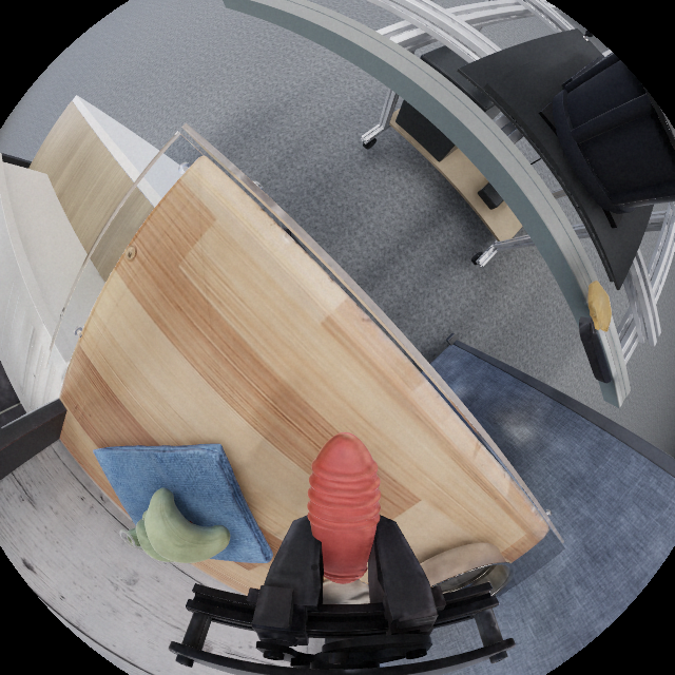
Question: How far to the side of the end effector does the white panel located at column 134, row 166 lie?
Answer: Left by 23.1 centimetres.

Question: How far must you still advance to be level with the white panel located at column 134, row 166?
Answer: 16.4 centimetres.

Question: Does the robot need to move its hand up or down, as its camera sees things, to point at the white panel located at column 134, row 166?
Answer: Up.

